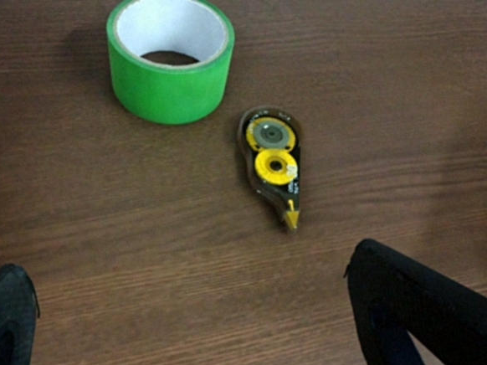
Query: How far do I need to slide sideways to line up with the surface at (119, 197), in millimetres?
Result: It comes to 42 millimetres to the left.
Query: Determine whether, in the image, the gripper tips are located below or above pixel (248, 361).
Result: In the image, the gripper tips are above pixel (248, 361).
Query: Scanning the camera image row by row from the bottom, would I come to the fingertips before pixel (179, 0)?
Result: Yep.
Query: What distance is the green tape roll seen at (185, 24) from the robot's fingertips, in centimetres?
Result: Something like 28.0 centimetres.
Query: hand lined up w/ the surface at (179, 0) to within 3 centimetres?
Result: yep
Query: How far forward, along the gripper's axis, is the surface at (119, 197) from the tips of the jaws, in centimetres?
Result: Looks like 15.7 centimetres.
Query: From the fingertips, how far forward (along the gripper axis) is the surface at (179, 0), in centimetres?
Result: 27.3 centimetres forward.
